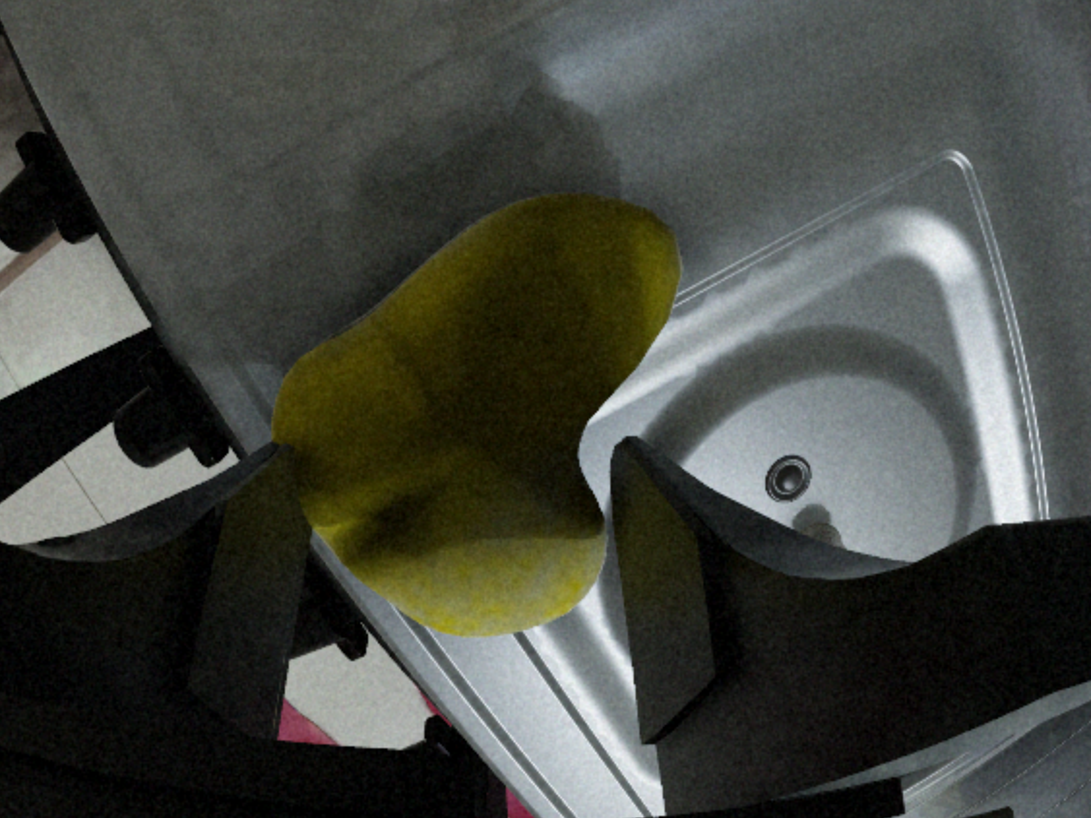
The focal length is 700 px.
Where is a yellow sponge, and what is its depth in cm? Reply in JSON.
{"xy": [475, 340], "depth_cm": 13.2}
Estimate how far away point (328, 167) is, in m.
0.157
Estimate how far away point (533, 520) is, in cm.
14.3
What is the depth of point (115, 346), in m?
0.406
